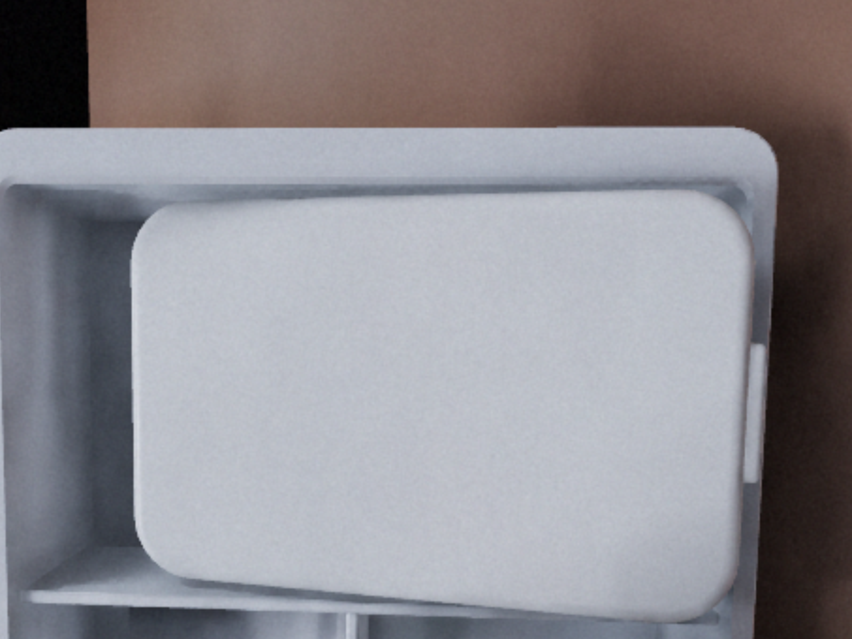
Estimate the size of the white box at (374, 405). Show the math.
Physical span ~ 11.2 cm
Edge pixels: (133, 405), (763, 405)
Span in the image = 763 - 133 = 630 px
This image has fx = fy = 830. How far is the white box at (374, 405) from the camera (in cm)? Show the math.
Distance = focal length * physical span / span in the image = 830 * 11.2 / 630 = 14.8 cm
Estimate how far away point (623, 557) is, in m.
0.14
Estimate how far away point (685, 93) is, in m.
0.18
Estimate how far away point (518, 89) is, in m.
0.22
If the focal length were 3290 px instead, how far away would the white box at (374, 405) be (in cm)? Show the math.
Distance = focal length * physical span / span in the image = 3290 * 11.2 / 630 = 58.5 cm
